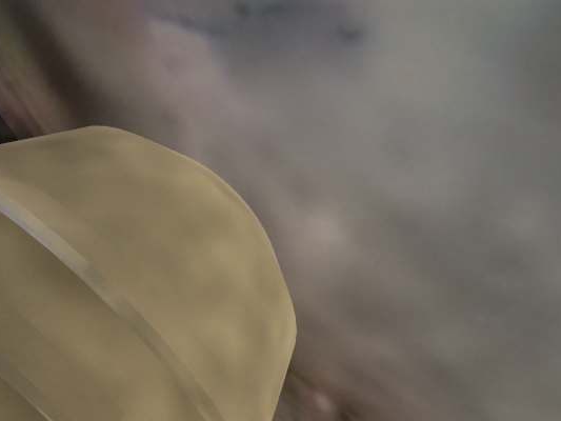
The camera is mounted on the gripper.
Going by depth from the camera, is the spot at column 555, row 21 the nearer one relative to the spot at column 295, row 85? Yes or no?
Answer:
yes
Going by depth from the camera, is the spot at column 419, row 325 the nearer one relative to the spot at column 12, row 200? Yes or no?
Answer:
no
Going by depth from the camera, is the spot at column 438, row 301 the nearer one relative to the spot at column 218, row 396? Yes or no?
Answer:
no
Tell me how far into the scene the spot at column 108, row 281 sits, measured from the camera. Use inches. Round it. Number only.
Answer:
3
